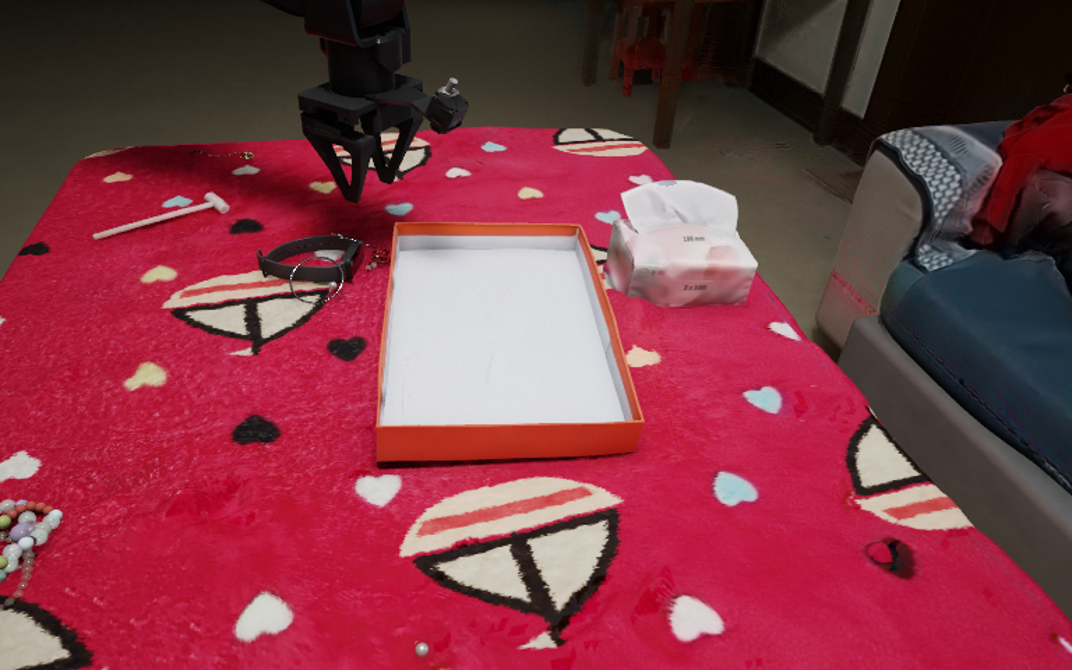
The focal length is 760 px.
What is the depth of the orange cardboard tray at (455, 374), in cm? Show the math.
Real size: about 19.9 cm
Edges: (381, 342), (619, 338)
Apparent size = sqrt((619 - 381)^2 + (342 - 338)^2) = 238 px
Distance = focal length * real size / apparent size = 760 * 19.9 / 238 = 63.5 cm
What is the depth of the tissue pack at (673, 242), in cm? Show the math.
Real size: about 13.7 cm
Edges: (613, 229), (756, 260)
Apparent size = sqrt((756 - 613)^2 + (260 - 229)^2) = 146 px
Distance = focal length * real size / apparent size = 760 * 13.7 / 146 = 71.3 cm
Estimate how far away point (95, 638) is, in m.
0.418
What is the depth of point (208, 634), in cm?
42.4
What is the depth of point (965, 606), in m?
0.463
